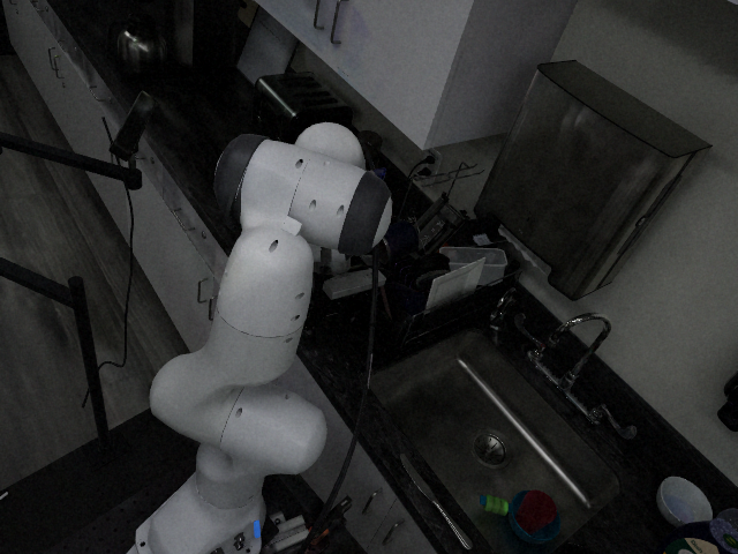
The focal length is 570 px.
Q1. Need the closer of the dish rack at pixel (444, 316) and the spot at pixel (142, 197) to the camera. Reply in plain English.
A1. Comparing how far the dish rack at pixel (444, 316) and the spot at pixel (142, 197) are from the camera, the nearer is the dish rack at pixel (444, 316).

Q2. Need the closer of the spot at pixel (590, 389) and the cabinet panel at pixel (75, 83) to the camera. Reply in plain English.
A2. Comparing how far the spot at pixel (590, 389) and the cabinet panel at pixel (75, 83) are from the camera, the nearer is the spot at pixel (590, 389).

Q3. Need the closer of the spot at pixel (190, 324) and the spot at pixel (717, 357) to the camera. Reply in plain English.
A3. Comparing how far the spot at pixel (190, 324) and the spot at pixel (717, 357) are from the camera, the nearer is the spot at pixel (717, 357).

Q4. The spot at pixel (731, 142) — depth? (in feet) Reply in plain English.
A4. The spot at pixel (731, 142) is at a depth of 3.5 feet.

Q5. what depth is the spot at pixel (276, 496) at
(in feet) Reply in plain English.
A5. Looking through the camera, the spot at pixel (276, 496) is about 3.7 feet away.

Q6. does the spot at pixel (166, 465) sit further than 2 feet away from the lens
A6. yep

